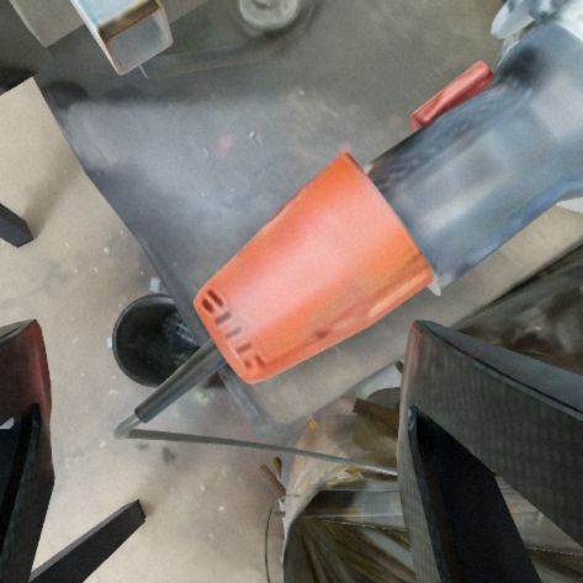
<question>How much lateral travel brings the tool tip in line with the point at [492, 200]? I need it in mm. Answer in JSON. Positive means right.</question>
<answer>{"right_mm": 109}</answer>
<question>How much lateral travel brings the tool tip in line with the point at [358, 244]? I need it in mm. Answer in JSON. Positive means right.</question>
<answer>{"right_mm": 54}</answer>
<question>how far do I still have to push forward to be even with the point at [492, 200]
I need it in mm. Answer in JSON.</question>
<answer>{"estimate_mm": 170}</answer>
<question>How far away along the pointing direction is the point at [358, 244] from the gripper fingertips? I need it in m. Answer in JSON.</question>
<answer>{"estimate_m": 0.159}</answer>
